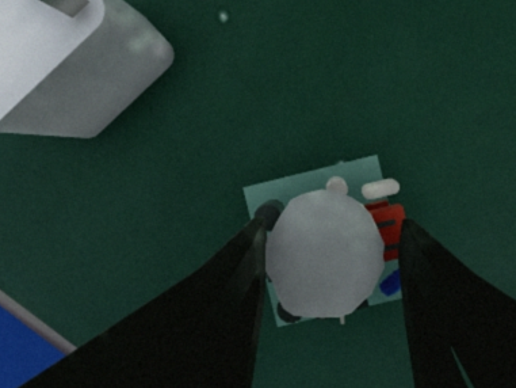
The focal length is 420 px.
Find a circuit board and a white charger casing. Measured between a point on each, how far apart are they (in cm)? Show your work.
Circuit board: at (336, 209), depth ≈ 11.1 cm
White charger casing: at (54, 18), depth ≈ 11.1 cm
Difference across the image ≈ 9.1 cm
Depth difference = 11.1 − 11.1 = 0.0 cm
Total distance = √(difference across the image² + depth difference²) = √(9.1² + 0.0²) = 9.1 cm
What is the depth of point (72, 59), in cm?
11.4
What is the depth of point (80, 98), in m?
0.13
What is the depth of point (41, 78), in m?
0.11
